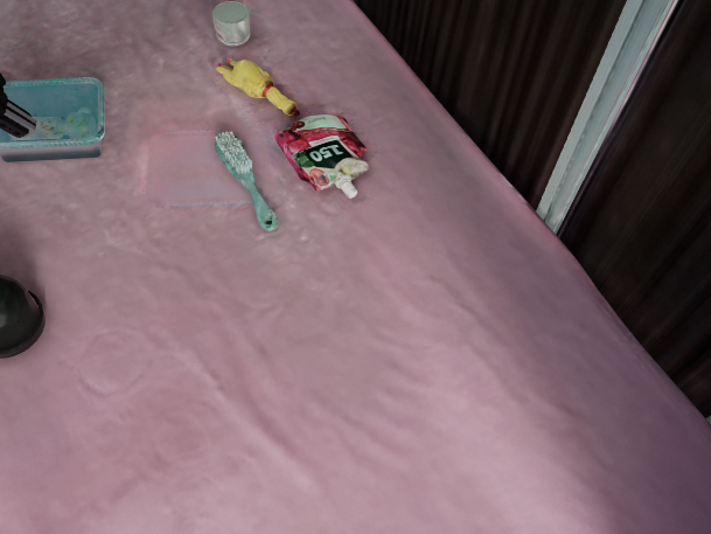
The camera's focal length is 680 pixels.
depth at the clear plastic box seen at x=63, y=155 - 87.6 cm
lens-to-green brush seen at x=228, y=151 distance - 87.4 cm
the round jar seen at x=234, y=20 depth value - 98.7 cm
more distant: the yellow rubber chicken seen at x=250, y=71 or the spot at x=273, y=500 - The yellow rubber chicken seen at x=250, y=71
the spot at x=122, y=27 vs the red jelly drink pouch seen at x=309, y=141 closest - The red jelly drink pouch seen at x=309, y=141
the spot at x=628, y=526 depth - 67.6 cm
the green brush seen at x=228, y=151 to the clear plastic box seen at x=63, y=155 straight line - 21.4 cm
